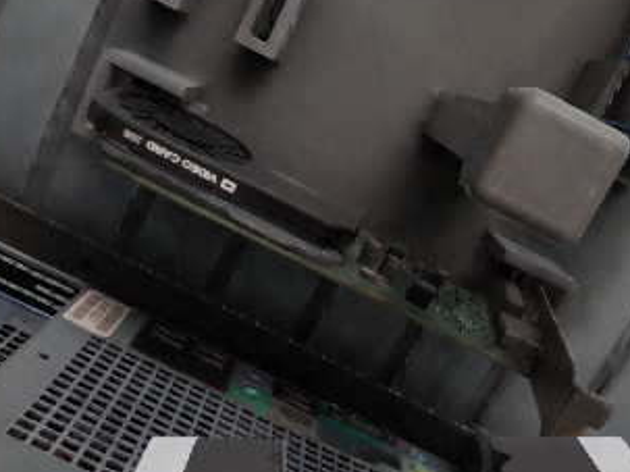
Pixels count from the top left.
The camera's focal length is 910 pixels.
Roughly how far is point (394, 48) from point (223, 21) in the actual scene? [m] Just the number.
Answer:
0.063
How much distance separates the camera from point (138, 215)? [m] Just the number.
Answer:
0.373
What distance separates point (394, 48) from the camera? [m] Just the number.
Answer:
0.340
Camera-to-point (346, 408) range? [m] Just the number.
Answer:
0.353
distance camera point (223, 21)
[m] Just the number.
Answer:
0.339
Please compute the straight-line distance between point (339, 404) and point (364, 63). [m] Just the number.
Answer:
0.130
